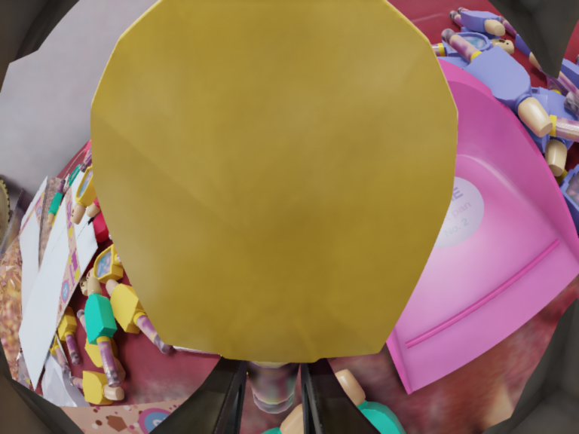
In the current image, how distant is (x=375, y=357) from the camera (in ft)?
0.679

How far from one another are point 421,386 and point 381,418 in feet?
0.156

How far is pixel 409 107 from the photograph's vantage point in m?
0.026

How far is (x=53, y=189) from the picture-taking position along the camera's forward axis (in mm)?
698

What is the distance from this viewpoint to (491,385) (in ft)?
0.494

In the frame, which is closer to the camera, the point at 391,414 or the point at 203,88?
the point at 203,88

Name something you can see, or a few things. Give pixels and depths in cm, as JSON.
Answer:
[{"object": "periwinkle toy", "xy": [492, 26], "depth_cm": 22.2}, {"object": "teal toy", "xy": [97, 313], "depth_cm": 29.9}, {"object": "flat white packaging", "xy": [27, 224], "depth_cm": 66.4}]

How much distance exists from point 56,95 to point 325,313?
1115 mm

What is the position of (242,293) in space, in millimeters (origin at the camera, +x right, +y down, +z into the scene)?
(-8, 13, 44)

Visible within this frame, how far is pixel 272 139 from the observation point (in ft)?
0.094

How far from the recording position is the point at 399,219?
0.115ft

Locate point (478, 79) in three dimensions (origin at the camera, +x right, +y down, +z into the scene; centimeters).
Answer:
(19.0, -13.8, 19.1)

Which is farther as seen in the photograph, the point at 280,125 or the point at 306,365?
the point at 306,365

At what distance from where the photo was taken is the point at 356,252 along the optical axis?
0.038 m

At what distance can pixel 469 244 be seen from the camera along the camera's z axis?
212 mm

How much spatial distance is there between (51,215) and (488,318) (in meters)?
1.032

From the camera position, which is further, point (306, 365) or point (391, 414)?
point (391, 414)

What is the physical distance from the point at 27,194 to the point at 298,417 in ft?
5.066
